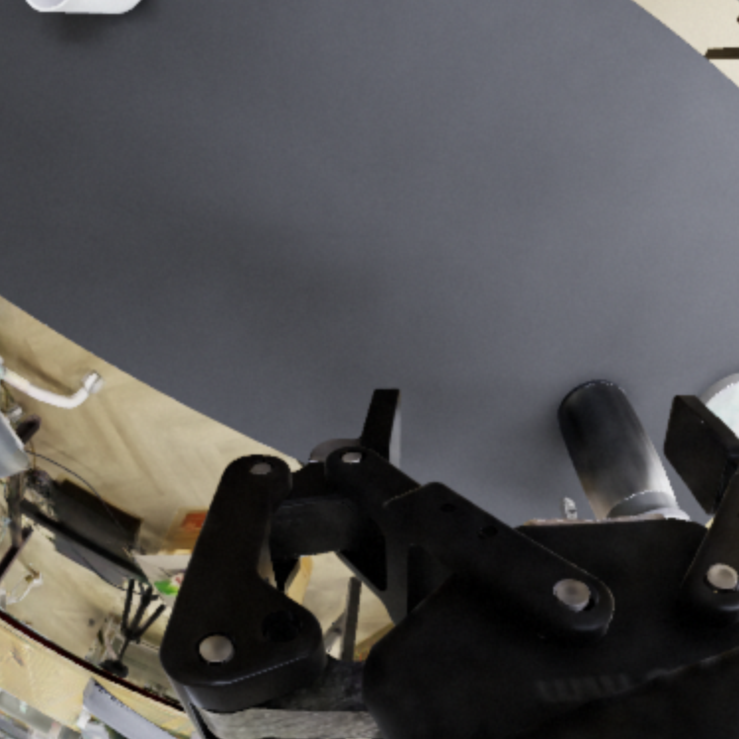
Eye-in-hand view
<question>What's the distance from my viewpoint to the tall lidded container at (625, 455) in centimeters?</question>
<answer>48.1 centimeters</answer>
<question>What's the distance from my viewpoint to pixel (532, 295) in centimeters?</question>
<answer>55.6 centimeters</answer>
<question>What's the distance from my viewpoint to pixel (455, 658) in centimeters?</question>
<answer>6.4 centimeters</answer>
<question>What's the distance from my viewpoint to pixel (309, 542) in centimeters?</question>
<answer>11.0 centimeters</answer>
<question>What's the distance from my viewpoint to pixel (518, 137) in centimeters?</question>
<answer>47.3 centimeters</answer>
